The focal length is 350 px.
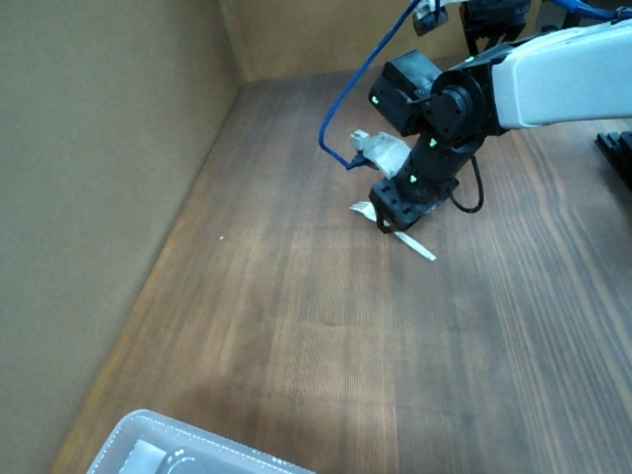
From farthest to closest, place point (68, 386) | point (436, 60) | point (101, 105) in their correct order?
point (436, 60)
point (101, 105)
point (68, 386)

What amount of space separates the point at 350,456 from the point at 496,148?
56.5 centimetres

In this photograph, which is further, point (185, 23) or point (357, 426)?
point (185, 23)

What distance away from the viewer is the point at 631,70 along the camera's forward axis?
0.680 feet

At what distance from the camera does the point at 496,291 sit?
468 millimetres

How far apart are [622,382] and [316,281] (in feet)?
1.152

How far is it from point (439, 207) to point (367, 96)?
0.410 m

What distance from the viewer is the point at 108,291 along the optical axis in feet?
1.558

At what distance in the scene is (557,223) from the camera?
0.529 m

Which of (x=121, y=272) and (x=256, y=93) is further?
(x=256, y=93)

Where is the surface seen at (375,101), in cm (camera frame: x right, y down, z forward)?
(6.5, -15.1, 39.7)

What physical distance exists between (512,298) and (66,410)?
0.564m

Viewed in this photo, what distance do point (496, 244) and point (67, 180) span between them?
57.2 cm

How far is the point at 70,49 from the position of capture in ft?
1.368

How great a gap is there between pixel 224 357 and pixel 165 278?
18.4cm

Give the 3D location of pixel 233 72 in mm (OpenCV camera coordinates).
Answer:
(-222, -435, 925)

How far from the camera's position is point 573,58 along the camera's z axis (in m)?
0.227

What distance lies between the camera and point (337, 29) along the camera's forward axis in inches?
35.29

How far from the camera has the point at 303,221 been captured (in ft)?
1.969

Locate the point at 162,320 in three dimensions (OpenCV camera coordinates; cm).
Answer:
(-22.4, 12.2, 50.0)

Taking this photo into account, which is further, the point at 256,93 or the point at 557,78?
the point at 256,93

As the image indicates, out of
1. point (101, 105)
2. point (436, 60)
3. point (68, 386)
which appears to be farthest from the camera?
point (436, 60)

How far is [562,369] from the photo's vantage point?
397mm
